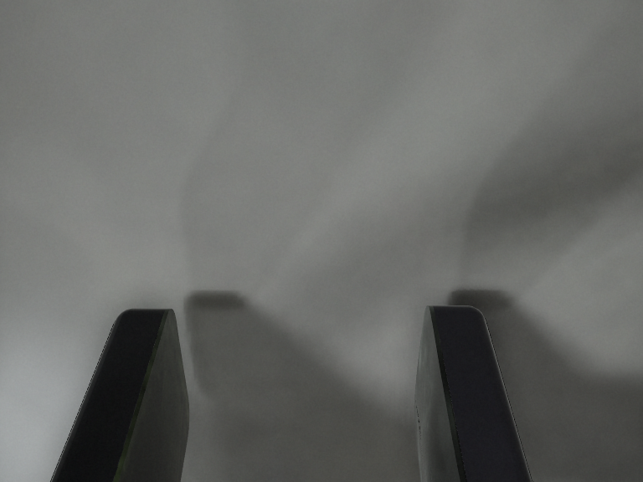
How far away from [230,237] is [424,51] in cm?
3.5

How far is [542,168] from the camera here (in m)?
0.09

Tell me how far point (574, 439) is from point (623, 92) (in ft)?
0.20

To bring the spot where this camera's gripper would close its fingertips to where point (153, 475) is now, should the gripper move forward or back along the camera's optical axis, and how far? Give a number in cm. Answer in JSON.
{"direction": "back", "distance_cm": 1.7}

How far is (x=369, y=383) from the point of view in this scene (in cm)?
10.6

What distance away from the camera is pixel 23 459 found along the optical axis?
0.12 meters

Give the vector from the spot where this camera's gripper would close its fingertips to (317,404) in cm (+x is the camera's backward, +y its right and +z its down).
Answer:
(-1.8, 0.2, 1.0)

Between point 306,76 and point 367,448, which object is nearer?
point 306,76

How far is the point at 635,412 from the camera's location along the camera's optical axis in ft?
0.36

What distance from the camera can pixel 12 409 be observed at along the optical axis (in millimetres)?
109

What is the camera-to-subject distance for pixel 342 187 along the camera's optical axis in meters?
0.09

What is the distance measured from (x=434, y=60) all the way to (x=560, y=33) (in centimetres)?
1.4

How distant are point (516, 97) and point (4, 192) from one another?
0.07m

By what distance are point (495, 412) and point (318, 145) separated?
1.49 inches

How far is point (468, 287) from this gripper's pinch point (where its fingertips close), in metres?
0.03

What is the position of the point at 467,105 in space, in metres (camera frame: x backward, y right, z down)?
(-0.080, 0.018, -0.016)

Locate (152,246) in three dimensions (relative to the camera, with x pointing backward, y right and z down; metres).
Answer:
(-0.091, -0.023, 0.001)

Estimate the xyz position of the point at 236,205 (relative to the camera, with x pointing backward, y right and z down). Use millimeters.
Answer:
(-88, -11, -5)

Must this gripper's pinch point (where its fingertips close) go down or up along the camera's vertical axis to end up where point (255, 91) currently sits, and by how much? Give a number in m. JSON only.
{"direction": "up", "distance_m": 0.034}

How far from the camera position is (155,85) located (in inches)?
3.11

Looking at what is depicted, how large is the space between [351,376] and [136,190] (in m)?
0.04

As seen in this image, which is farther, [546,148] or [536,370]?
[536,370]

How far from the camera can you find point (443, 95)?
0.08 metres

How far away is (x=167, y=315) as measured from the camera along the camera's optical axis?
0.267 feet
